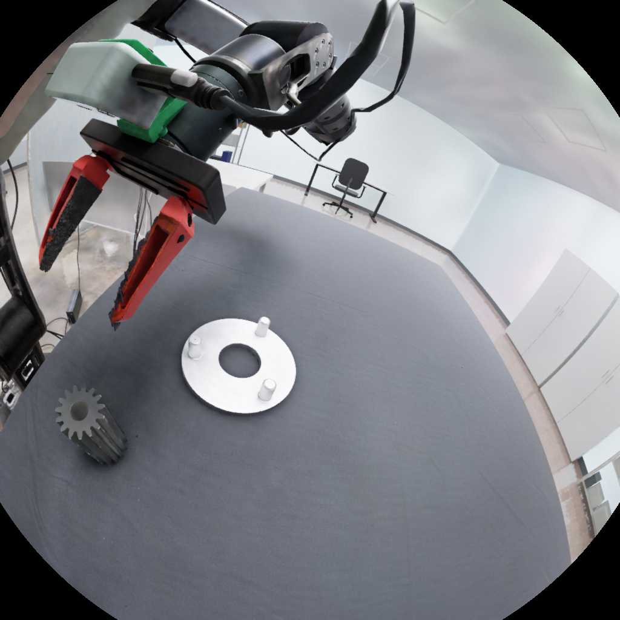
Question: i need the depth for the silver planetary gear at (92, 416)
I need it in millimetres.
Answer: 112 millimetres

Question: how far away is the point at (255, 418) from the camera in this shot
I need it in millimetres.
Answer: 241 millimetres

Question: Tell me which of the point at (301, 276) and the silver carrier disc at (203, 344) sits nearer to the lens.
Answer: The silver carrier disc at (203, 344)

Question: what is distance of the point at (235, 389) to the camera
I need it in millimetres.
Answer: 250 millimetres

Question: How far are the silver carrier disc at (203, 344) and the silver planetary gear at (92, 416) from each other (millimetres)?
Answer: 168 millimetres

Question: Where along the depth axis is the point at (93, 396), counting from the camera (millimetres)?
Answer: 124 millimetres

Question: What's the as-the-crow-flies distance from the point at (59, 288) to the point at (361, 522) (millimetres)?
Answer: 2053 millimetres

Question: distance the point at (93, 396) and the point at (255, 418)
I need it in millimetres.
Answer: 161 millimetres

